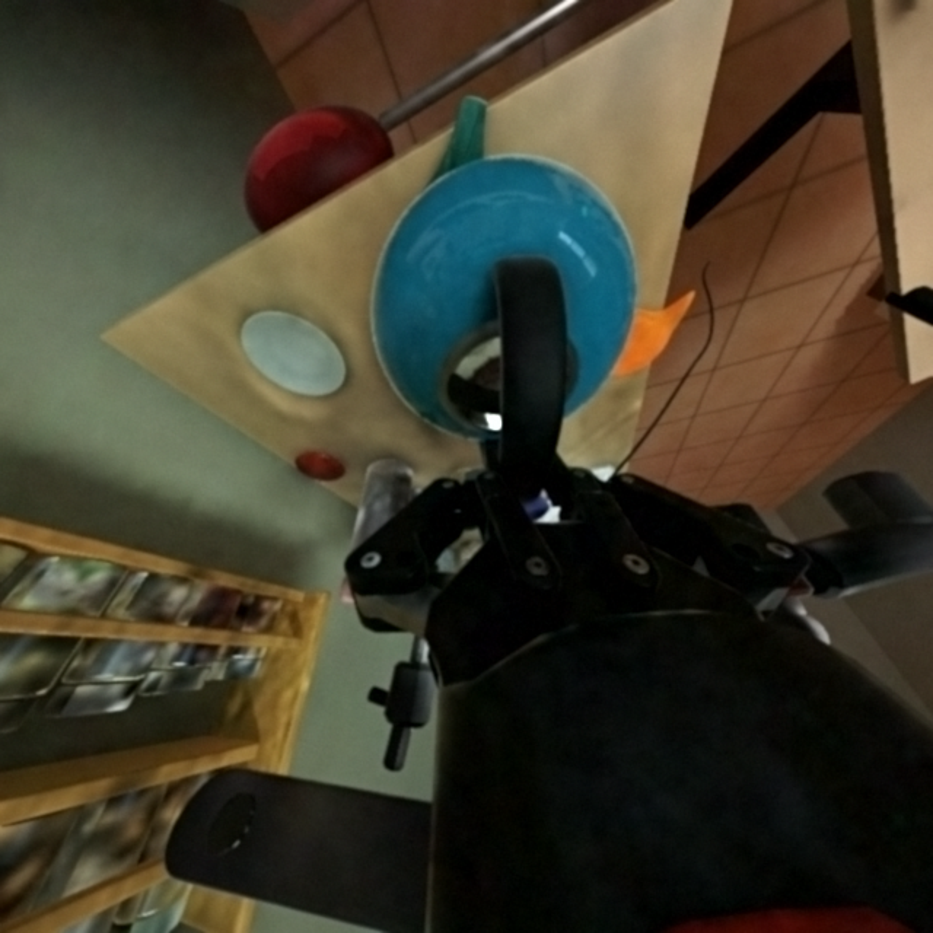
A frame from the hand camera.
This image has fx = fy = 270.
**The small shallow dish near column 309, row 354, the red lid near column 324, row 470: which is nearer to the fingertips?**
the small shallow dish

